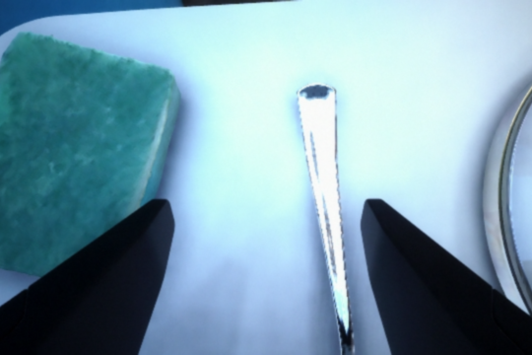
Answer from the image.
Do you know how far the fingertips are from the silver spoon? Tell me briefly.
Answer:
The Euclidean distance from the gripper fingertips to the silver spoon is 50 millimetres.
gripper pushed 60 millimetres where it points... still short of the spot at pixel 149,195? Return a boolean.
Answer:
false
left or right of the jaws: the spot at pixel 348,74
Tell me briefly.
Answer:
The spot at pixel 348,74 is positioned to the gripper's right.
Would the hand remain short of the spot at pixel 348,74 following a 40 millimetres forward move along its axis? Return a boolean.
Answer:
true
